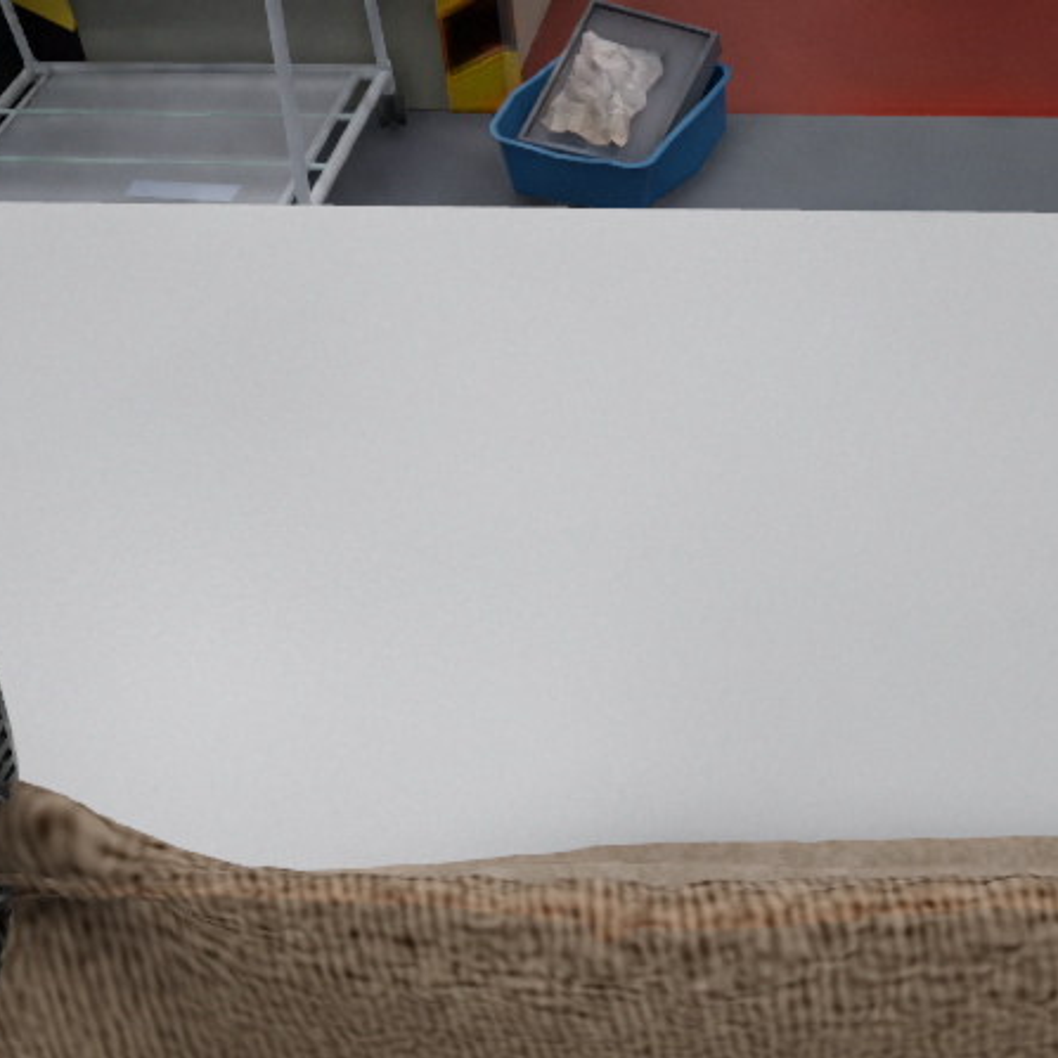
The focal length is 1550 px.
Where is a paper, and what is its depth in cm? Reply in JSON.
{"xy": [595, 81], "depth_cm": 199.2}
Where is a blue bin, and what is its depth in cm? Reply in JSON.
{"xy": [697, 145], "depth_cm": 198.2}
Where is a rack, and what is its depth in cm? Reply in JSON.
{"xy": [74, 152], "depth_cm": 203.1}
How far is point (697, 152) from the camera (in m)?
1.985
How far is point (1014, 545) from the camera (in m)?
0.363
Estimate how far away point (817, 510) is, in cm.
37.8
